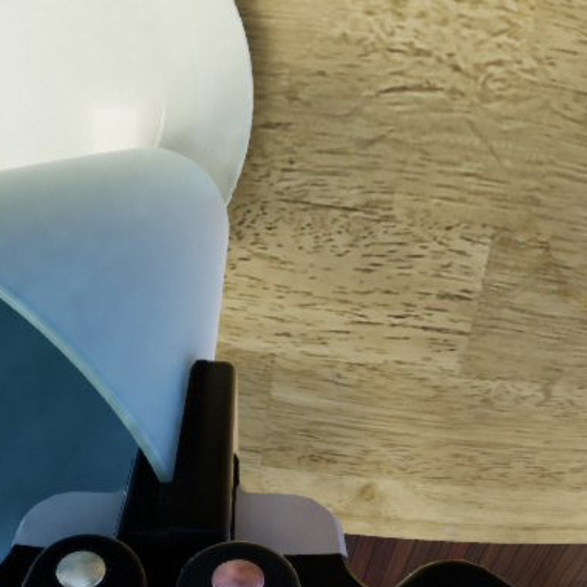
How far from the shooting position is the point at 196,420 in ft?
0.23

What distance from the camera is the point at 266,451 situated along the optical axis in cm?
26.2

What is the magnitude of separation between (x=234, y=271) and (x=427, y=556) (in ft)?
5.22

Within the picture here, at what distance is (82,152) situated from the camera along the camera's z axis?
0.667 feet

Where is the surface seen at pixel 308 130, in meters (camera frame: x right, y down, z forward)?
(0.006, -0.060, 0.202)

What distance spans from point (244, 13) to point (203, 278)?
12.3cm

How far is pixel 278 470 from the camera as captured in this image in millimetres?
266

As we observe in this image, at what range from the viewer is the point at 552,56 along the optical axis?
185 mm

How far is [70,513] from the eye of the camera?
0.194 feet

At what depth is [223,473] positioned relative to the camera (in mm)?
63

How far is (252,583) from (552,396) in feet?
0.77

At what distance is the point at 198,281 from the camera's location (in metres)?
0.11

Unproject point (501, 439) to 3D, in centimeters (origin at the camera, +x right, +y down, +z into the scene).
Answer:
(10.1, 7.0, 25.3)

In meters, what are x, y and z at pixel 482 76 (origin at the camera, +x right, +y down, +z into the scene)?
(0.071, -0.080, 0.190)

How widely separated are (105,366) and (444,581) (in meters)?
0.04

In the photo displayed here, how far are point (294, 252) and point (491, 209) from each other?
0.264 feet

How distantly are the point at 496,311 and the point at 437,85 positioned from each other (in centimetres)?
9.6

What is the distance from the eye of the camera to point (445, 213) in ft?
0.69
